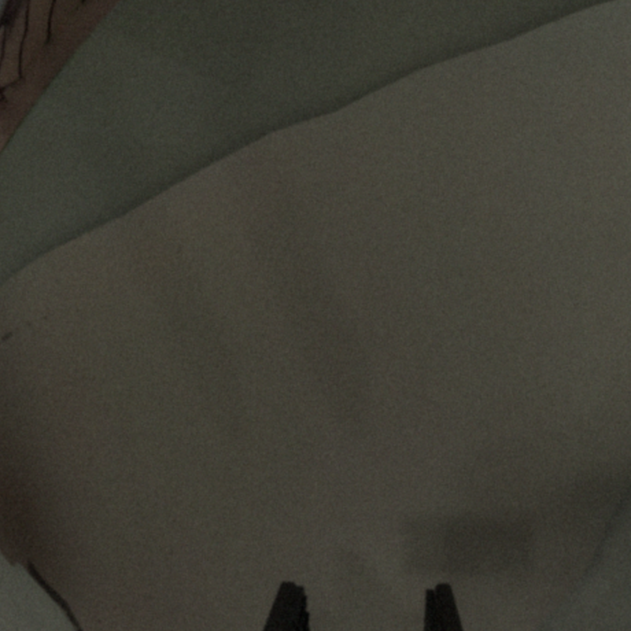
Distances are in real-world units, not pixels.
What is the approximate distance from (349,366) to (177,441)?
63mm

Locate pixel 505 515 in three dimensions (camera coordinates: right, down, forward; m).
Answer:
(0.062, 0.068, 0.150)

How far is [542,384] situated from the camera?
0.14 metres

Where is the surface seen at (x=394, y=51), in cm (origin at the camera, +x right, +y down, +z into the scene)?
(2.1, -7.8, 13.1)

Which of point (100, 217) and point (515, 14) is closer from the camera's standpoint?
point (515, 14)

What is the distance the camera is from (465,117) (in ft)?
0.43

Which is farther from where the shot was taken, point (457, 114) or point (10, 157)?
point (10, 157)

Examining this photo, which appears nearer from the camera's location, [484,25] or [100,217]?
[484,25]

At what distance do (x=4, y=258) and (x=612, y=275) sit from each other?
8.09 inches

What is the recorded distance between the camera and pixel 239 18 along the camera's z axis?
134 millimetres

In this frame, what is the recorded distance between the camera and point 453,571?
15.6cm

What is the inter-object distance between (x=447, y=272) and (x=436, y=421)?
4.6 centimetres

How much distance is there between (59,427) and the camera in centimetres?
16.3

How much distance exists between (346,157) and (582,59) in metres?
0.08

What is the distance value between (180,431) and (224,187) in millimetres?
78

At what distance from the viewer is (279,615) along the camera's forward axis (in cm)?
10.5

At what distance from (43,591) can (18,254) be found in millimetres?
152

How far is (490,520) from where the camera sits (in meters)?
0.15

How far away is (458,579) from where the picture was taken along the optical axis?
157 mm

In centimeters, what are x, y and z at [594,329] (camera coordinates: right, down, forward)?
(8.5, 0.5, 13.6)

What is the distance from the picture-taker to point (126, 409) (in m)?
0.16
